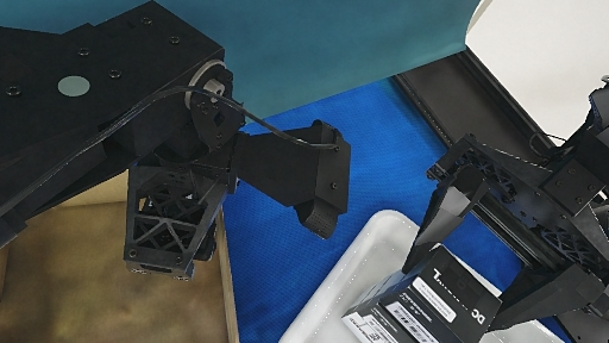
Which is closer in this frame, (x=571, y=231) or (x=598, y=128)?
(x=598, y=128)

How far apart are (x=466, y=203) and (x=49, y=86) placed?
0.254m

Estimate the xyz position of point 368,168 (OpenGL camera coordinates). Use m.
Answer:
(0.088, 0.004, -0.503)

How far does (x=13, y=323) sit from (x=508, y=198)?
441mm

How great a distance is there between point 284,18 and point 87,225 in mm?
310

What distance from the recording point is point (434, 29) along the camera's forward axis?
58.0cm

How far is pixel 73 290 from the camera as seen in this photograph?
354mm

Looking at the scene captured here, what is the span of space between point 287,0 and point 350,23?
0.113 metres

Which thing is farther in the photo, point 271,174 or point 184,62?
point 271,174

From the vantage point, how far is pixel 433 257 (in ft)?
0.881

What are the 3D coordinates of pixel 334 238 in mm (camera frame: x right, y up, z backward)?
(37, -82, -443)

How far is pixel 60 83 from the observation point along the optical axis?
0.133m

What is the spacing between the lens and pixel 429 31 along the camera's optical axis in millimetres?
578

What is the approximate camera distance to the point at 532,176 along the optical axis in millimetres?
259

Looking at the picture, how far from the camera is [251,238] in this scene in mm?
421

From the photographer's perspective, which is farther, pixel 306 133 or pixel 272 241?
pixel 272 241

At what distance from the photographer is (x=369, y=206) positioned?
0.475 meters

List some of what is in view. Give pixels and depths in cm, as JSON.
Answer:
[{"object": "box", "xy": [438, 303], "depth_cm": 25.3}]
